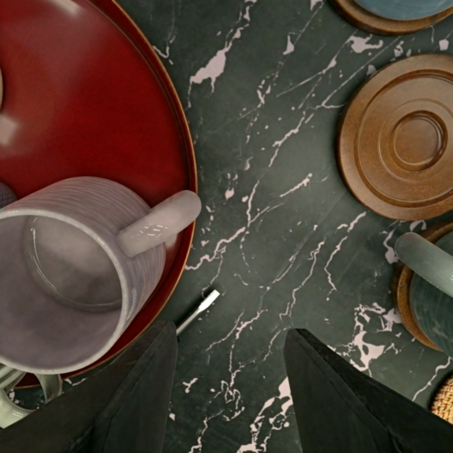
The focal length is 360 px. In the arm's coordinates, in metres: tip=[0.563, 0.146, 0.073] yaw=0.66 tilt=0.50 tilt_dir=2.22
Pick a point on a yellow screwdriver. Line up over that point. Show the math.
Yellow screwdriver: at (210, 298)
Where the gripper would land: (226, 218)
Gap right in the picture: about -0.012 m
Gap up in the picture: about -0.059 m
Picture right, in the arm's axes = (cos(yaw), sin(yaw)) = (cos(0.66), sin(0.66)) = (0.790, 0.613)
Picture up, in the arm's axes = (-sin(yaw), cos(yaw)) = (-0.613, 0.790)
Move = gap right * picture right + gap up * picture up = -0.012 * (0.790, 0.613) + (-0.059) * (-0.613, 0.790) = (0.027, -0.054) m
Goal = tip + move = (0.563, 0.146) + (0.027, -0.054) = (0.590, 0.092) m
Length of the move = sqrt(0.027^2 + (-0.054)^2) = 0.060 m
Already lined up (within 0.02 m)? 0.060 >= 0.02, so no
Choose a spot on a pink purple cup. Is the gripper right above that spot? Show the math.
Pink purple cup: at (92, 236)
Where the gripper would land: (226, 218)
Gap right in the picture: about -0.066 m
Gap up in the picture: about 0.011 m (as if seen from straight overhead; perspective puts the point's pixel below the landing spot)
Picture right, in the arm's axes = (cos(yaw), sin(yaw)) = (cos(0.66), sin(0.66)) = (0.790, 0.613)
Picture up, in the arm's axes = (-sin(yaw), cos(yaw)) = (-0.613, 0.790)
Move = gap right * picture right + gap up * picture up = -0.066 * (0.790, 0.613) + 0.011 * (-0.613, 0.790) = (-0.059, -0.032) m
Goal = tip + move = (0.563, 0.146) + (-0.059, -0.032) = (0.504, 0.114) m
Length of the move = sqrt((-0.059)^2 + (-0.032)^2) = 0.067 m
Lined up (within 0.02 m)? 0.067 >= 0.02, so no
